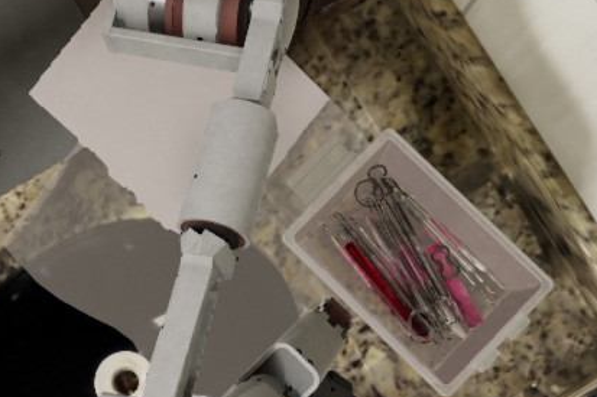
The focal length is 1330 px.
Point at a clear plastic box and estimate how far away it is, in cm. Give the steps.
Pixel: (506, 315)
Opposite edges: (309, 156), (501, 342)
Size in the image = √((501 - 309)² + (342 - 156)²) = 267 px
Real size ≈ 22.0 cm
Depth = focal length × real size / size in the image = 1330 × 22.0 / 267 = 109.6 cm
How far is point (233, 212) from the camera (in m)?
0.91
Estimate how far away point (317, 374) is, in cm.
95.7
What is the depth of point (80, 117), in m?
1.21
